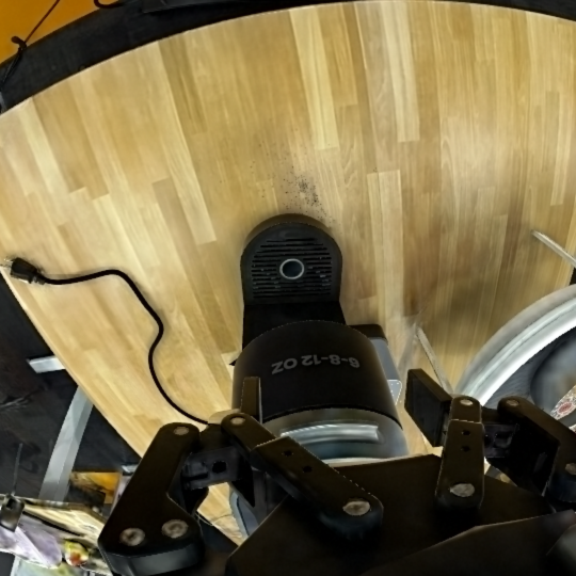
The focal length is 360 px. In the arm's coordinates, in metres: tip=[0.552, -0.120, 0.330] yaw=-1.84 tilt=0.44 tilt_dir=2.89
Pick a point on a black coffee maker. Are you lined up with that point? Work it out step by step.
Black coffee maker: pixel (294, 270)
Where the gripper would land: (290, 189)
Error right in the picture: about 0.007 m
Error up in the picture: about -0.106 m
Picture right, in the arm's axes = (cos(yaw), sin(yaw)) = (cos(-1.84), sin(-1.84)) = (-0.266, -0.964)
Picture up, in the arm's axes = (-sin(yaw), cos(yaw)) = (0.964, -0.266)
Move = error right * picture right + error up * picture up = 0.007 * (-0.266, -0.964) + (-0.106) * (0.964, -0.266) = (-0.104, 0.021) m
Goal = tip + move = (0.552, -0.120) + (-0.104, 0.021) = (0.448, -0.099) m
Distance to move = sqrt((-0.104)^2 + 0.021^2) = 0.106 m
Lined up (within 0.02 m)? 0.106 >= 0.02, so no
